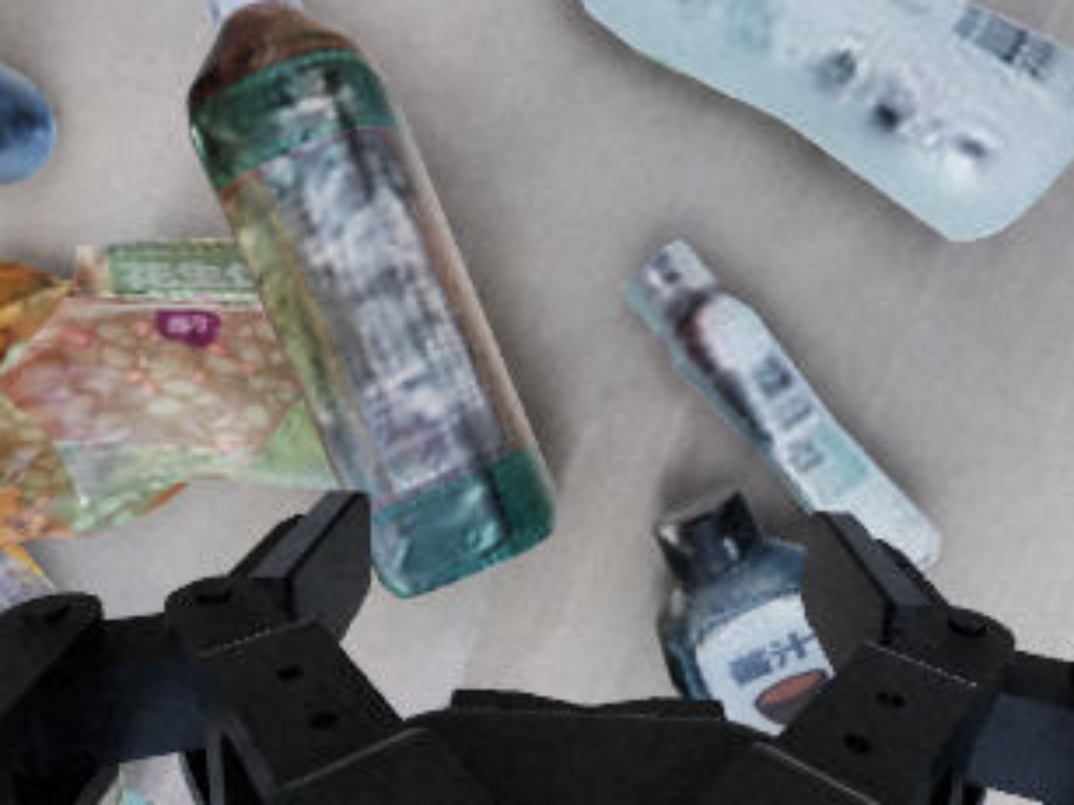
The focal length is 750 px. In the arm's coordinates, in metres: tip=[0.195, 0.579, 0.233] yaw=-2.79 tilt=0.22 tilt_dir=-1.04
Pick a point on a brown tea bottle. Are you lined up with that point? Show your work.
Brown tea bottle: at (264, 145)
Where the gripper would land: (601, 457)
Gap right in the image: about -0.103 m
Gap up in the image: about 0.096 m
Image right, in the arm's axes = (cos(yaw), sin(yaw)) = (cos(-2.79), sin(-2.79)) = (-0.939, -0.344)
Image up, in the arm's axes = (-sin(yaw), cos(yaw)) = (0.344, -0.939)
Move = gap right * image right + gap up * image up = -0.103 * (-0.939, -0.344) + 0.096 * (0.344, -0.939) = (0.130, -0.055) m
Target = tip + move = (0.195, 0.579) + (0.130, -0.055) = (0.325, 0.524) m
Length of the move = sqrt(0.130^2 + (-0.055)^2) = 0.141 m
Lined up (within 0.02 m)? 0.141 >= 0.02, so no
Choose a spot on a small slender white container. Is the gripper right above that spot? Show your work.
Small slender white container: at (746, 376)
Where the gripper would land: (601, 457)
Gap right in the image: about 0.050 m
Gap up in the image: about 0.034 m
Image right, in the arm's axes = (cos(yaw), sin(yaw)) = (cos(-2.79), sin(-2.79)) = (-0.939, -0.344)
Image up, in the arm's axes = (-sin(yaw), cos(yaw)) = (0.344, -0.939)
Move = gap right * image right + gap up * image up = 0.050 * (-0.939, -0.344) + 0.034 * (0.344, -0.939) = (-0.035, -0.049) m
Target = tip + move = (0.195, 0.579) + (-0.035, -0.049) = (0.160, 0.530) m
Length of the move = sqrt((-0.035)^2 + (-0.049)^2) = 0.060 m
Lined up (within 0.02 m)? 0.060 >= 0.02, so no
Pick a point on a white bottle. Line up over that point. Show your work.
White bottle: at (960, 134)
Where the gripper would land: (601, 457)
Gap right in the image: about 0.104 m
Gap up in the image: about 0.108 m
Image right, in the arm's axes = (cos(yaw), sin(yaw)) = (cos(-2.79), sin(-2.79)) = (-0.939, -0.344)
Image up, in the arm's axes = (-sin(yaw), cos(yaw)) = (0.344, -0.939)
Move = gap right * image right + gap up * image up = 0.104 * (-0.939, -0.344) + 0.108 * (0.344, -0.939) = (-0.061, -0.137) m
Target = tip + move = (0.195, 0.579) + (-0.061, -0.137) = (0.134, 0.442) m
Length of the move = sqrt((-0.061)^2 + (-0.137)^2) = 0.150 m
Lined up to begin with (within 0.02 m)? 0.150 >= 0.02, so no
